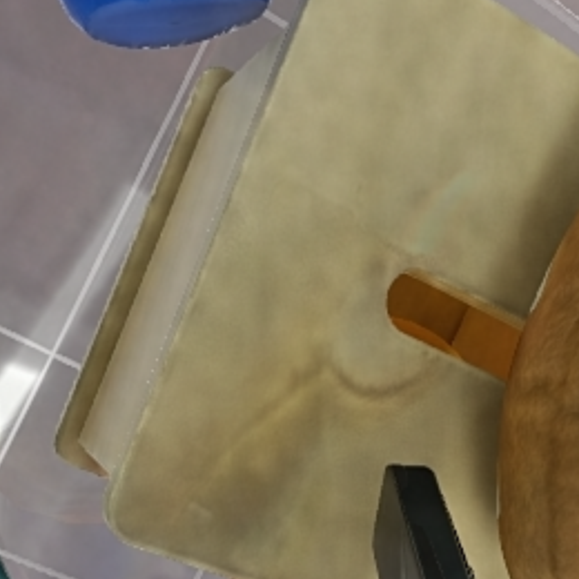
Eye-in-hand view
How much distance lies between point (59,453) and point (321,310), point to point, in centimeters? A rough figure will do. roughly 12cm
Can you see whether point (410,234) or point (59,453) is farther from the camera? point (59,453)
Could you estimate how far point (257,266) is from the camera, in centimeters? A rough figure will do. roughly 17cm
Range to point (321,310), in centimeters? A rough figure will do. roughly 18cm
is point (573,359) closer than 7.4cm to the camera nope
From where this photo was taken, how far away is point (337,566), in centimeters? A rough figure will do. roughly 17cm
